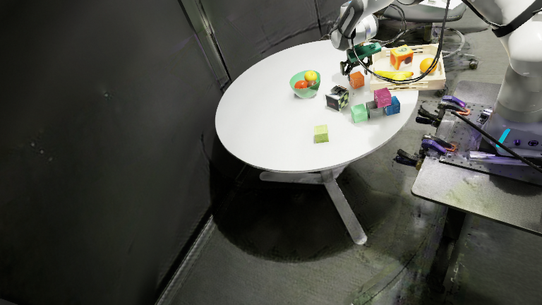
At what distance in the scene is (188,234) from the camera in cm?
187.6

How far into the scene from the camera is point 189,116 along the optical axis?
1.72 metres

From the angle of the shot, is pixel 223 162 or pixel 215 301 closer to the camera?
pixel 215 301

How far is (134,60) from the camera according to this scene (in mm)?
1371

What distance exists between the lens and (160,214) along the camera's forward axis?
1.65 m

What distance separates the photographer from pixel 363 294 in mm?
1529

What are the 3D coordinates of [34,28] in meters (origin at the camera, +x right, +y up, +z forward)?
(-0.800, 0.419, 1.034)

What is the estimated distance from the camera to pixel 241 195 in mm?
2158

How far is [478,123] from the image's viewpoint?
1.06 meters

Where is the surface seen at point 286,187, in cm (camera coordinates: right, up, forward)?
(10.9, -24.1, 210.2)

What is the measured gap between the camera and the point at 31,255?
113.7 cm

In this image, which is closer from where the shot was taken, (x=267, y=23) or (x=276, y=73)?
(x=276, y=73)

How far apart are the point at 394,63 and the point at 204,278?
1568mm

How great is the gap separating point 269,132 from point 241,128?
0.16 m

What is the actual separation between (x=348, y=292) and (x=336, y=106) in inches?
37.15

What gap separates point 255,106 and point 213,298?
1092 mm

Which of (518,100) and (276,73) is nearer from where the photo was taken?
(518,100)
